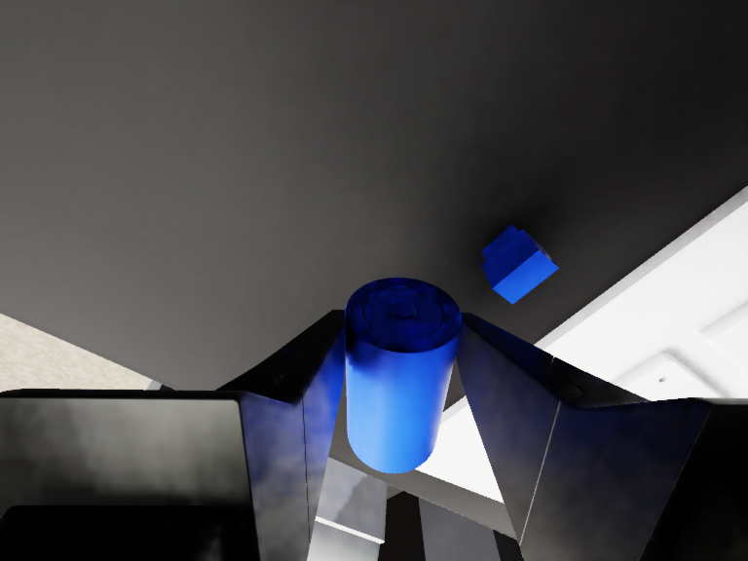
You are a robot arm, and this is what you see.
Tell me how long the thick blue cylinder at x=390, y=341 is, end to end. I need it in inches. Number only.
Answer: 2.5
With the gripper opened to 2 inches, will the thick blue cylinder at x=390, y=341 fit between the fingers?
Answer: Yes.
